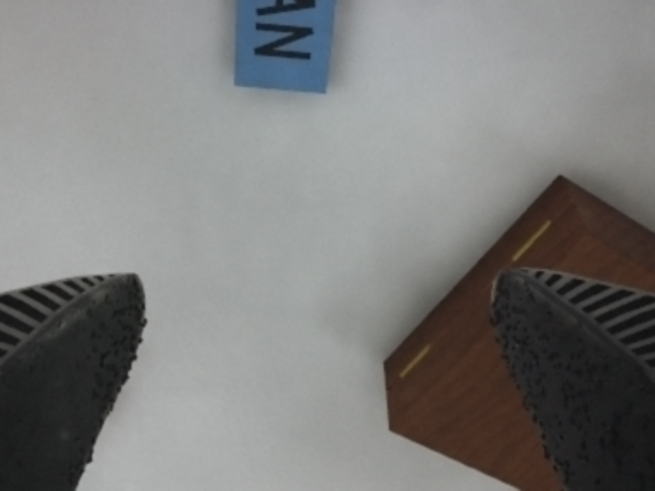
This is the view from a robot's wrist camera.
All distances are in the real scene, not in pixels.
Going straight from pixel (12, 336) to pixel (241, 323) covers 15 centimetres.
Going straight from pixel (649, 369) to pixel (582, 462) covers 2 centimetres.
Going straight from pixel (635, 74) to pixel (36, 335) covers 16 centimetres.
The depth at pixel (36, 335) is 9 centimetres.
As for pixel (635, 74) and pixel (649, 369), the farther away is pixel (635, 74).
In camera coordinates, pixel (241, 323) has a depth of 24 centimetres.
Measured from the camera, pixel (12, 336) is 9 centimetres away.
